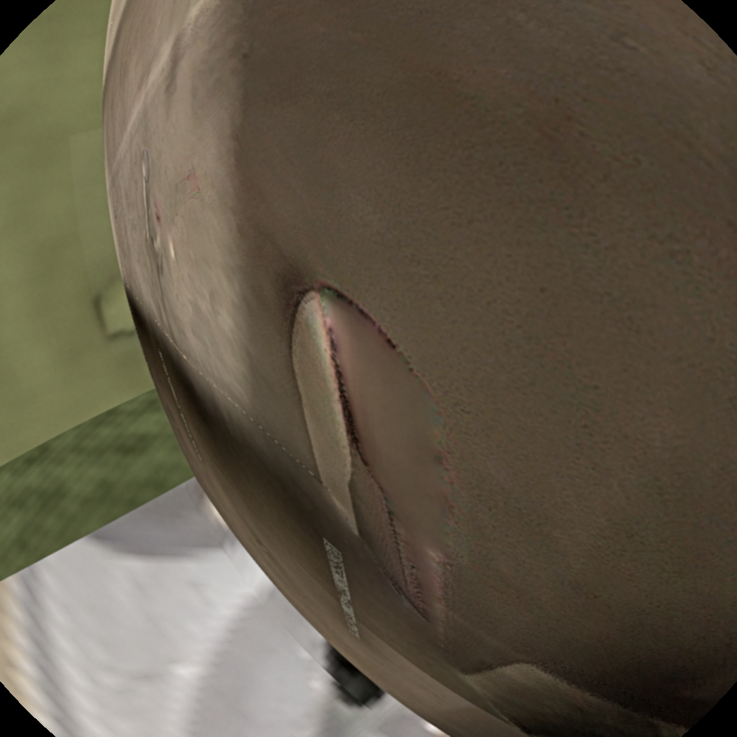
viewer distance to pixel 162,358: 57.2 cm.
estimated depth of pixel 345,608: 32.4 cm.
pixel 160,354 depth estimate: 56.8 cm.
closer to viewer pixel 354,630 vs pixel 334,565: Pixel 334,565.
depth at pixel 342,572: 25.4 cm.
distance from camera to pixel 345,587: 27.5 cm.
